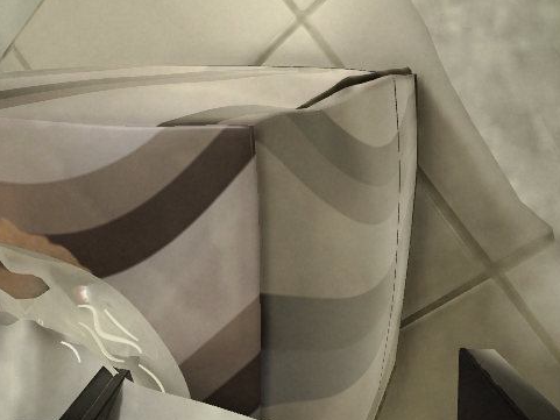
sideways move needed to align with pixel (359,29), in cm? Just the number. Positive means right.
2
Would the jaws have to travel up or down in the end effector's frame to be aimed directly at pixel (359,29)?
up
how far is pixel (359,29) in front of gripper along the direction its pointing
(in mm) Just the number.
90
